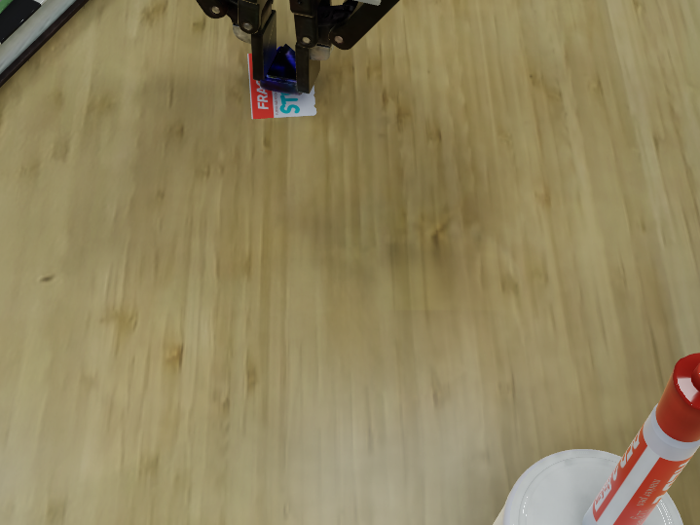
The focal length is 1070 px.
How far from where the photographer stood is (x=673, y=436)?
12.20 inches

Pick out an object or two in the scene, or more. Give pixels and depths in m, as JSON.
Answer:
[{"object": "black blue wedge", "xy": [275, 75], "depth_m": 0.602}, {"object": "book", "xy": [3, 41], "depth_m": 0.593}]

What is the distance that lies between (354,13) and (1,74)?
21.6 cm

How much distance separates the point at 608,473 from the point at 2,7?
420 mm

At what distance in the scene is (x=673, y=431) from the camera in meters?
0.308

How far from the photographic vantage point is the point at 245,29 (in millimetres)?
574

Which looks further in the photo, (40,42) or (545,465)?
(40,42)

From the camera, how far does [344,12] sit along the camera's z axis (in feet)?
1.858

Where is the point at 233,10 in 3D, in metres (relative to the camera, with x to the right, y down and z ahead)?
(-0.062, -0.135, 0.573)

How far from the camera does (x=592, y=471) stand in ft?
1.329

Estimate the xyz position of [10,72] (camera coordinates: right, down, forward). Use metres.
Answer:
(-0.196, -0.110, 0.613)

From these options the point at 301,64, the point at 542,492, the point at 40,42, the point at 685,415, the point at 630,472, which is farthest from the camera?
the point at 40,42

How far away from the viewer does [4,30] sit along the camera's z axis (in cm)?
59.6

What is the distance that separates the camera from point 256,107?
2.000ft

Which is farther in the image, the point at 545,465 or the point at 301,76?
the point at 301,76

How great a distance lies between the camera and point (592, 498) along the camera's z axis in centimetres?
39.9

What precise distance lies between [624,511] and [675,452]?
49mm
